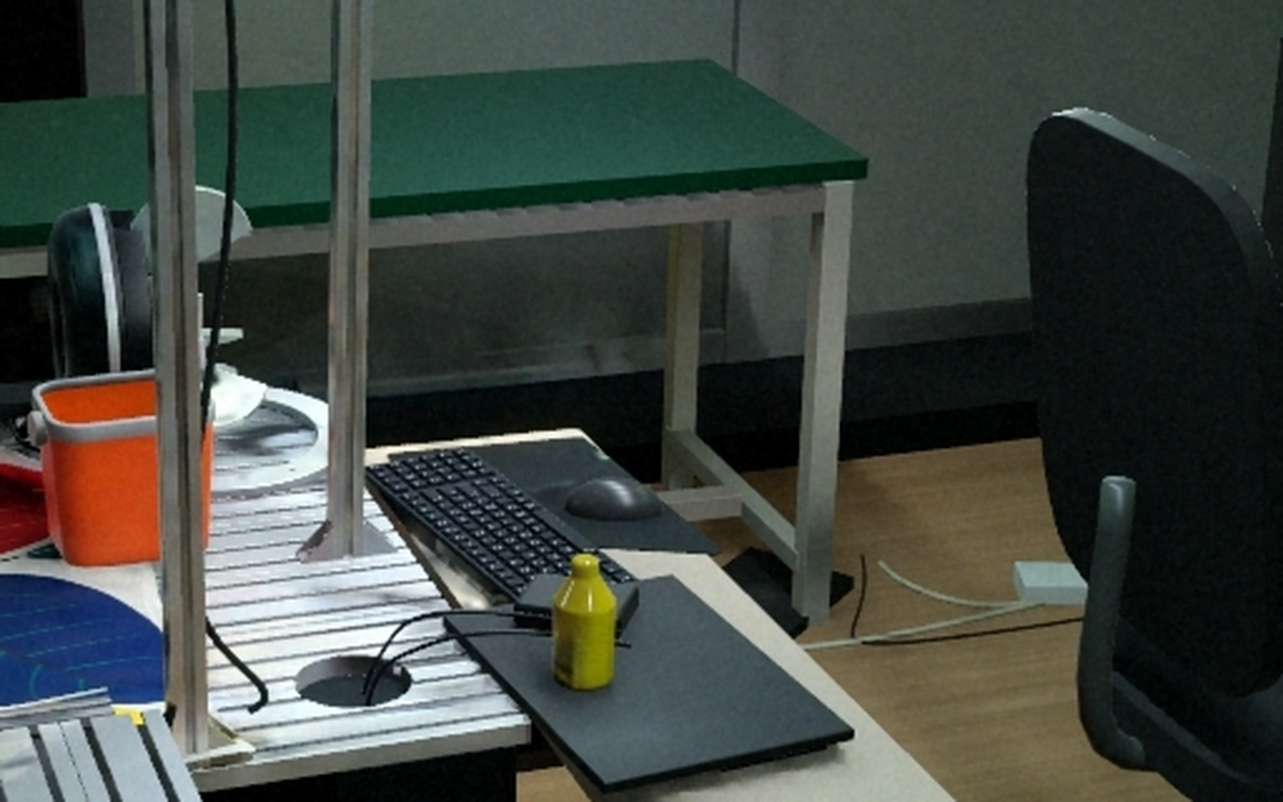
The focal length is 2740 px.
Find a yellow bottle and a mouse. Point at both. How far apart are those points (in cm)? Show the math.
Yellow bottle: pixel (585, 650), depth ≈ 233.2 cm
Mouse: pixel (647, 505), depth ≈ 275.9 cm
Offset in the image plane ≈ 12.0 cm
Depth offset = 275.9 − 233.2 = 42.7 cm
Distance = √(offset in the image plane² + depth offset²) = √(12.0² + 42.7²) = 44.4 cm
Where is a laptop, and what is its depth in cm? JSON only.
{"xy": [647, 728], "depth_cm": 229.1}
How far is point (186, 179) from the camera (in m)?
2.04
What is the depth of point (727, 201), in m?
3.90
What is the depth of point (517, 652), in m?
2.42
